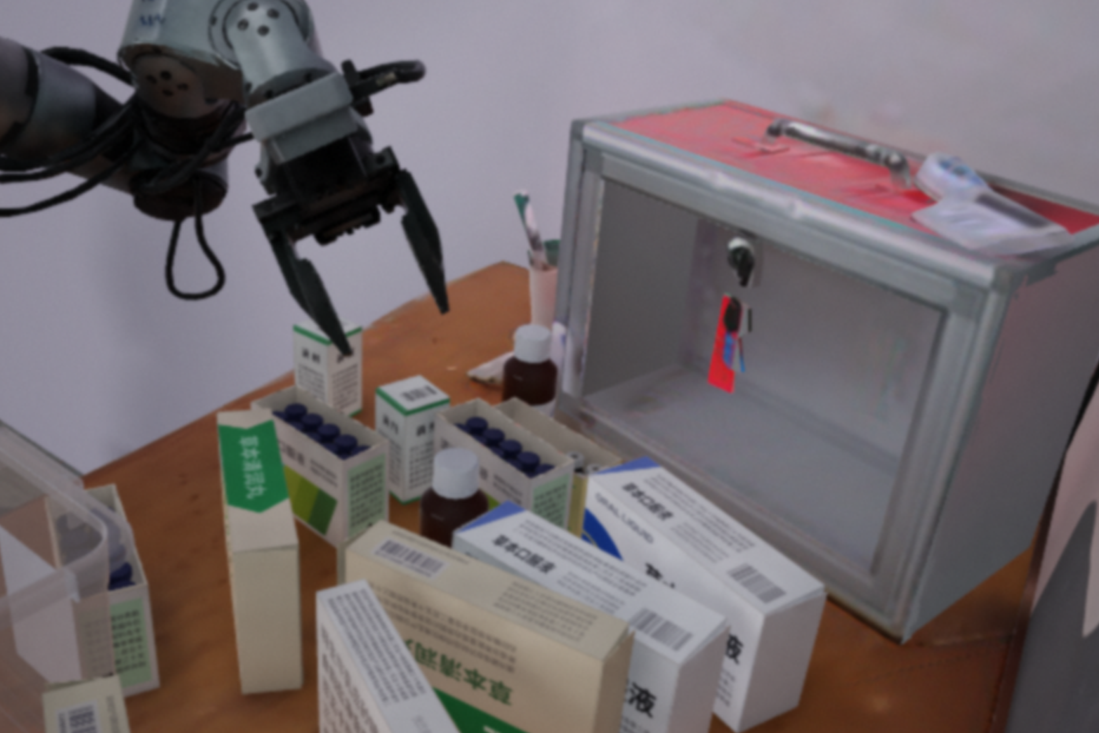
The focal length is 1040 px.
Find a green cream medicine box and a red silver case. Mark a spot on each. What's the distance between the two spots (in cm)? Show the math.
Green cream medicine box: at (269, 669), depth ≈ 57.0 cm
Red silver case: at (931, 254), depth ≈ 56.2 cm
Difference across the image ≈ 42.6 cm
Depth difference = 57.0 − 56.2 = 0.8 cm
Total distance = √(difference across the image² + depth difference²) = √(42.6² + 0.8²) = 42.6 cm
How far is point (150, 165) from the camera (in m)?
0.669
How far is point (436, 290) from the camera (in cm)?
53.4
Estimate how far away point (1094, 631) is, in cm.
43.9
